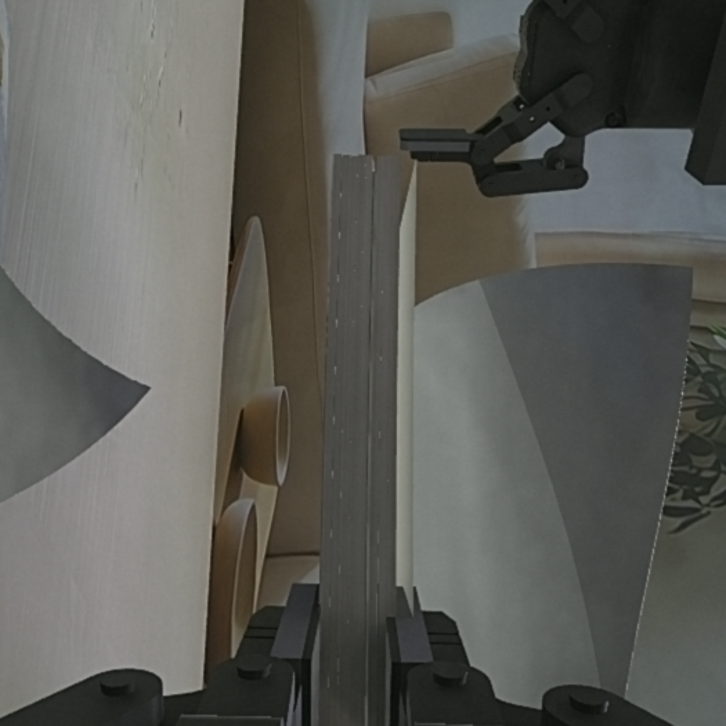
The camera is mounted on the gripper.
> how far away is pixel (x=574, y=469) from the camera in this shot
17.3 cm
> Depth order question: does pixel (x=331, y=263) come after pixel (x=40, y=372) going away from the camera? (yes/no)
No
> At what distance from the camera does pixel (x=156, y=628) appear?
60.3 cm
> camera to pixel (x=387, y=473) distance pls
13.9 cm
